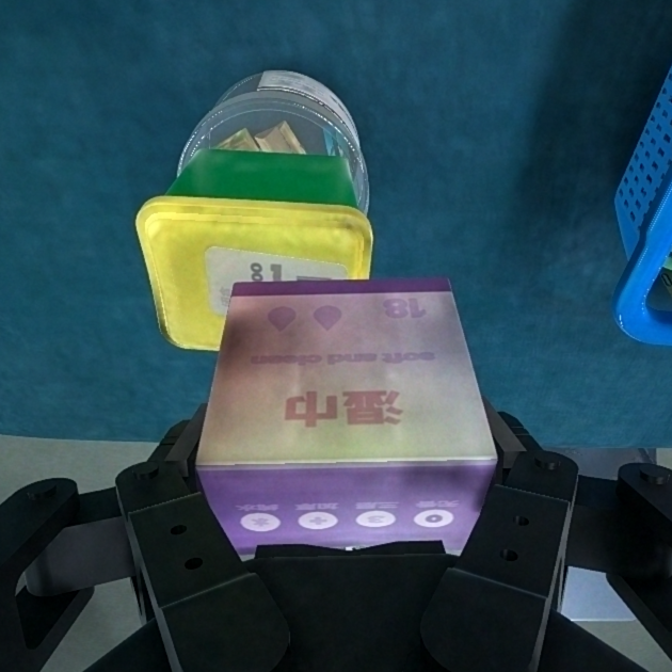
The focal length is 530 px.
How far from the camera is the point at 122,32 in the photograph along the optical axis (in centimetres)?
28.7

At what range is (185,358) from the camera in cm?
43.6

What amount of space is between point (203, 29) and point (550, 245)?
26.2 cm

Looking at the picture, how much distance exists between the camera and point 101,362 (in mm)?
437

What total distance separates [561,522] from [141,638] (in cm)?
6.2

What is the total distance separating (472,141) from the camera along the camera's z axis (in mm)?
327

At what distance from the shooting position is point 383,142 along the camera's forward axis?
0.326 metres

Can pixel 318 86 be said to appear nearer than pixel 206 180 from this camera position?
No

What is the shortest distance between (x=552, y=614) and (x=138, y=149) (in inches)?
13.18

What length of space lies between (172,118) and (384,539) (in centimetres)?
27.8

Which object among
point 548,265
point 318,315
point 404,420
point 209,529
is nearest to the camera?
point 209,529

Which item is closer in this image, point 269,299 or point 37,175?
point 269,299

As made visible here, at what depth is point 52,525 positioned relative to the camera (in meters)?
0.095

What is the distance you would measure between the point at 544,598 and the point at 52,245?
390mm

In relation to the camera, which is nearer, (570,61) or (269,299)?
(269,299)

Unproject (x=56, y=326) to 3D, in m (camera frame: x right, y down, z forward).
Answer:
(-0.220, -0.007, 0.413)

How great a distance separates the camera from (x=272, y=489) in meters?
0.121

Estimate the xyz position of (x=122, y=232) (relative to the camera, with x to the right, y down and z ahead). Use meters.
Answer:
(-0.147, -0.072, 0.362)

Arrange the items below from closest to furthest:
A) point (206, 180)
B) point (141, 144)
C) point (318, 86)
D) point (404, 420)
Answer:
point (404, 420) → point (206, 180) → point (318, 86) → point (141, 144)

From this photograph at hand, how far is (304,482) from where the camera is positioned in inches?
4.69

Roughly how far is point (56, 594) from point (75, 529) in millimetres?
14

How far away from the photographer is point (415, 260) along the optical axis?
380 mm

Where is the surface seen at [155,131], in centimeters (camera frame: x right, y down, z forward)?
(-11.0, -12.4, 32.0)
